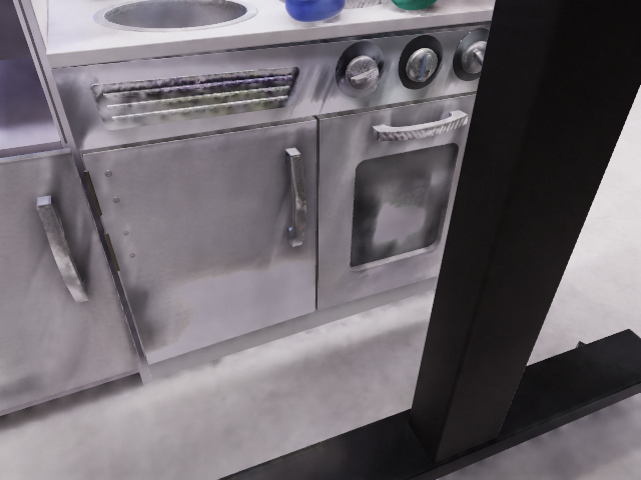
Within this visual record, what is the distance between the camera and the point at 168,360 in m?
0.647

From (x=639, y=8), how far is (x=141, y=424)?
62.7 centimetres

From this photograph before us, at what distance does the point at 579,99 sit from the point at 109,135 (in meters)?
0.377

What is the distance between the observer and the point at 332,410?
0.621 meters

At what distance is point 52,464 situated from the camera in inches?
22.01

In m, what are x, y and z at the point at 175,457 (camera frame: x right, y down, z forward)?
(-0.169, 0.254, 0.568)

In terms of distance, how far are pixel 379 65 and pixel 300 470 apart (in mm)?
421

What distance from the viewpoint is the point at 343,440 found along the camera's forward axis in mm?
502

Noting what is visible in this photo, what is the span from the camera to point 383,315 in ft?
2.488

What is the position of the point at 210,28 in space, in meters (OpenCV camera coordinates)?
(-0.102, -0.196, 0.451)

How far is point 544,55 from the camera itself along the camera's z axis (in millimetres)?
250

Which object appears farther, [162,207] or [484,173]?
[162,207]

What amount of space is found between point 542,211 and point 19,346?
0.531 m

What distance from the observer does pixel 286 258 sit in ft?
2.031

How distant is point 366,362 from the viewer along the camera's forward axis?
68.4 centimetres

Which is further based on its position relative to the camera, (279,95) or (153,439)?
(153,439)

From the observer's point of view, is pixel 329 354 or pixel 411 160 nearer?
pixel 411 160
